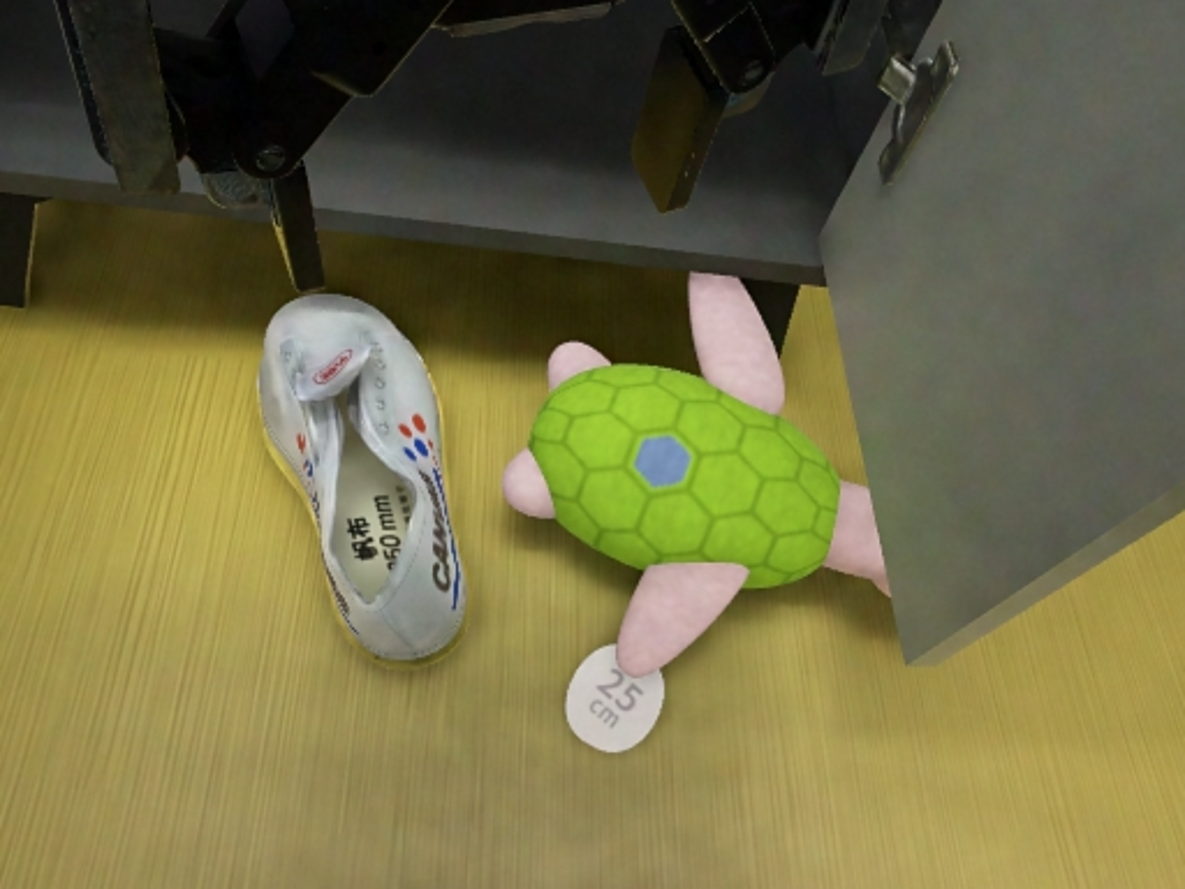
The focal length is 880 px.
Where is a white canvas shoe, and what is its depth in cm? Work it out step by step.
Location: (396, 545)
Edges: (305, 505), (446, 448)
Span in pixels = sqrt((446 - 305)^2 + (505 - 448)^2) = 152 px
True span: about 8.7 cm
Distance = focal length * true span / span in pixels = 880 * 8.7 / 152 = 50.4 cm
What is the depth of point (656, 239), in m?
0.473
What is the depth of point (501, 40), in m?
0.530
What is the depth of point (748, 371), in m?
0.470
